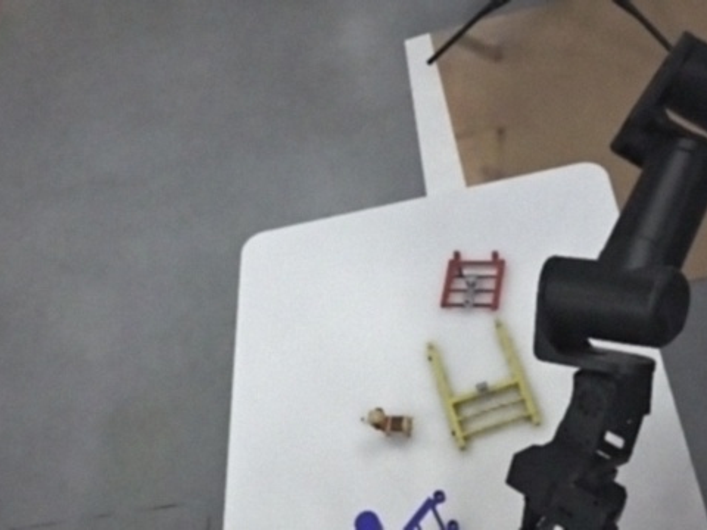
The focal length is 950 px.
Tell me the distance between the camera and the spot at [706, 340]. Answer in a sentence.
Along the camera's viewing axis, the spot at [706, 340] is 2.14 m out.

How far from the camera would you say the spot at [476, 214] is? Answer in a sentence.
The camera is separated from the spot at [476, 214] by 1.49 m.

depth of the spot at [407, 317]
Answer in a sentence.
From the viewpoint of this photo, the spot at [407, 317] is 1.40 m away.

